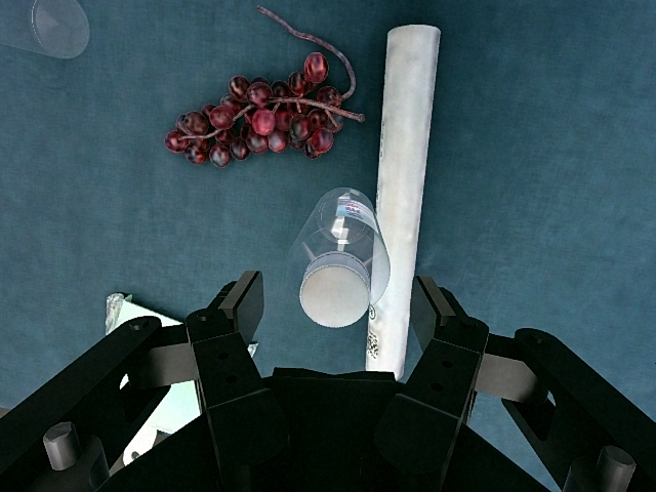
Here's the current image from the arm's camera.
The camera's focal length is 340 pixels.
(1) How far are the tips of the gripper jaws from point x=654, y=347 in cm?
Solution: 40.0 cm
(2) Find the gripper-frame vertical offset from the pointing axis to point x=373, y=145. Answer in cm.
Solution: Up: 5.9 cm
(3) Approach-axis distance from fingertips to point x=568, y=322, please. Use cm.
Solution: 17.6 cm
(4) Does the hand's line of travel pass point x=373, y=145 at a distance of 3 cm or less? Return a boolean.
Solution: False
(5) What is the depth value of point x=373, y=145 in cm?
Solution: 30.0 cm
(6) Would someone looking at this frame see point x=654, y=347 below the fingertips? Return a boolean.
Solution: True
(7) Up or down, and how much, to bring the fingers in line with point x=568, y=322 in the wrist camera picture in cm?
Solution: Down: 11.5 cm
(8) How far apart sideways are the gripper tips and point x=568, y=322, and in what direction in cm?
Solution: Right: 23.6 cm
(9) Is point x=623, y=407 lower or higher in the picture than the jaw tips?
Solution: Lower
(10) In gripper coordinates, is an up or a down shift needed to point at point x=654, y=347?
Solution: Down
